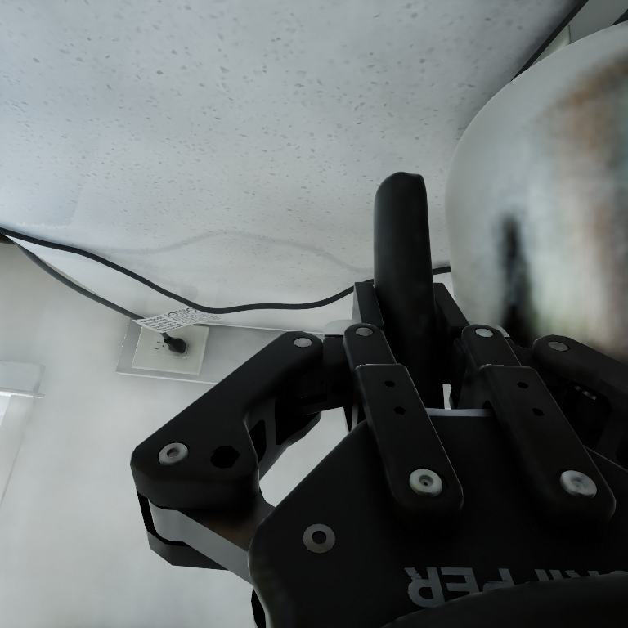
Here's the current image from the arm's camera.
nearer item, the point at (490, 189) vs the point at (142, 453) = the point at (142, 453)
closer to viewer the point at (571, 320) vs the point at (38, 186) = the point at (571, 320)
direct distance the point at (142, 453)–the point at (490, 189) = 15.3 centimetres
